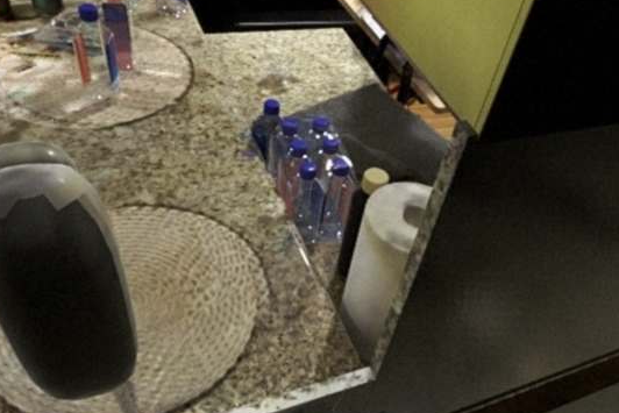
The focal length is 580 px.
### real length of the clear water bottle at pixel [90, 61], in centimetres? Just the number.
15.0

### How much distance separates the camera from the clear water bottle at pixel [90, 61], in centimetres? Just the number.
103.9

